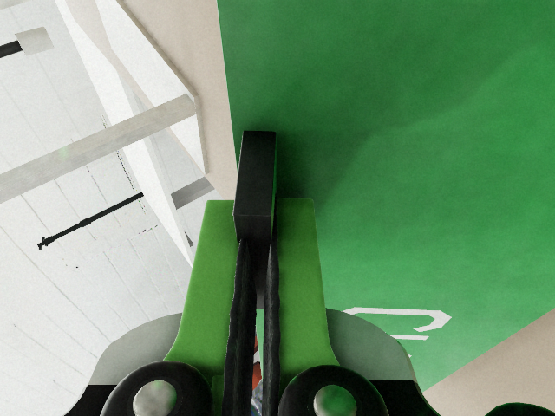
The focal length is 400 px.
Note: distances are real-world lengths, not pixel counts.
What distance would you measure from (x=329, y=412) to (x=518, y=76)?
54mm

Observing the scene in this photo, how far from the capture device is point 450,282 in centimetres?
12.1

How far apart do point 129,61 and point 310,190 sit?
0.699 m

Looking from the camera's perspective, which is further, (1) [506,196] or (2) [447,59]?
(1) [506,196]

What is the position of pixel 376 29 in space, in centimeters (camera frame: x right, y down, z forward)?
(1.4, -2.4, 5.5)

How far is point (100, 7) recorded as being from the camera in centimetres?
67.2

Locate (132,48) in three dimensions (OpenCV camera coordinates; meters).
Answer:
(-0.226, -0.247, 0.629)

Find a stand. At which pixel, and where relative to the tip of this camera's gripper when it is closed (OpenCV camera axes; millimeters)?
(187, 125), offset (-125, -126, 492)

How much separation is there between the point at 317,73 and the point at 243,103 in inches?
0.53

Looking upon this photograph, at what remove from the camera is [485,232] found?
9.7 centimetres

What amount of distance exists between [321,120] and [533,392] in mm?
265

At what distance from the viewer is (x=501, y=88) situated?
6.3 cm

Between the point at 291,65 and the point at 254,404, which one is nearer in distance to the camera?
the point at 291,65

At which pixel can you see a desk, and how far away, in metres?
[143,159], 1.649 metres

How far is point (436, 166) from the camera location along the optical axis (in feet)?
0.256

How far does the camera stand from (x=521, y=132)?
7.0 cm

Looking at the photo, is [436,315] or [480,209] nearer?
[480,209]

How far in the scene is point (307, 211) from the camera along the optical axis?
0.252 feet

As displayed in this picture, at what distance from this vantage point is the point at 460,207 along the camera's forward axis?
0.089 metres
